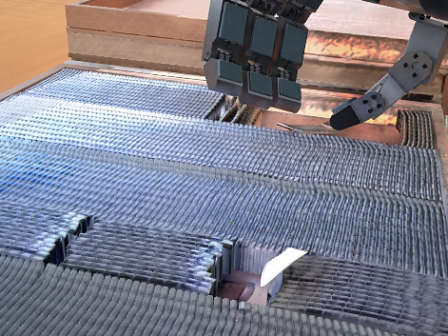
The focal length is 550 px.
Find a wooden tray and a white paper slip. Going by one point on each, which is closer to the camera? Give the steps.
Wooden tray: at (178, 56), depth ≈ 57.1 cm
White paper slip: at (286, 260), depth ≈ 27.9 cm
Compare the depths: 27.9 < 57.1
Closer to the camera: white paper slip
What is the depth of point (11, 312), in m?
0.249
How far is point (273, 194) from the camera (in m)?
0.359
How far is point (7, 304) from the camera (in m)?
0.254
